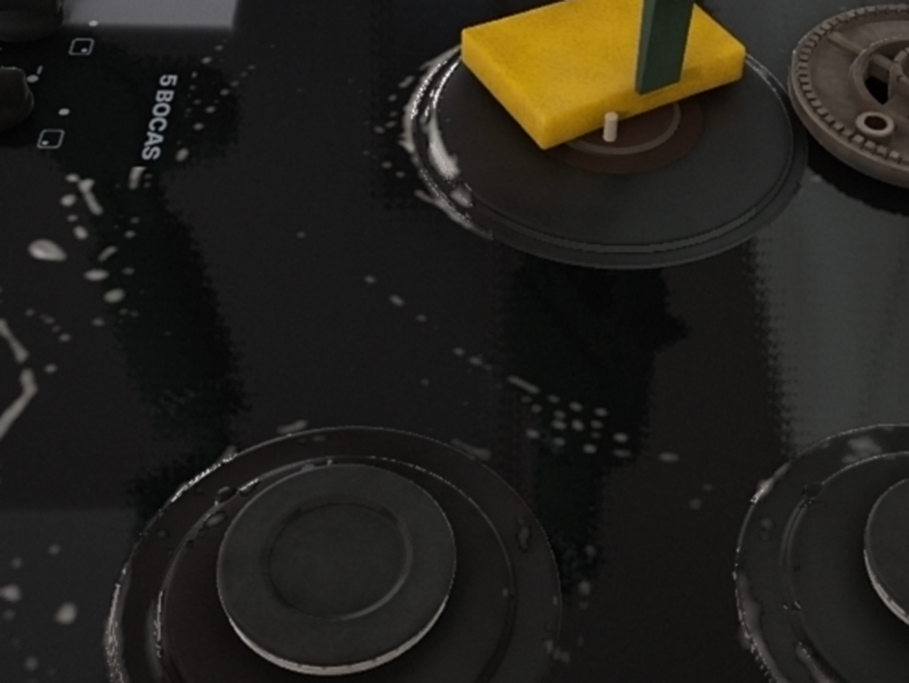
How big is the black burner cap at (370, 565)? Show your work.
Physical size: about 8.2 cm
Edge pixels: (217, 565), (454, 565)
Size in pixels = 454 - 217 = 237 px
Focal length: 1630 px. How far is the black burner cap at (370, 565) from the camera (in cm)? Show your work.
Distance = focal length * physical size / size in pixels = 1630 * 8.2 / 237 = 56.4 cm
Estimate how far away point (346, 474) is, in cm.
59.7
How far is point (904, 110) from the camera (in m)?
0.809
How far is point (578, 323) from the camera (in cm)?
70.2
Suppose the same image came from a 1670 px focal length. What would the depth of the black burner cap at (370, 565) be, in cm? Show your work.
Distance = focal length * physical size / size in pixels = 1670 * 8.2 / 237 = 57.8 cm
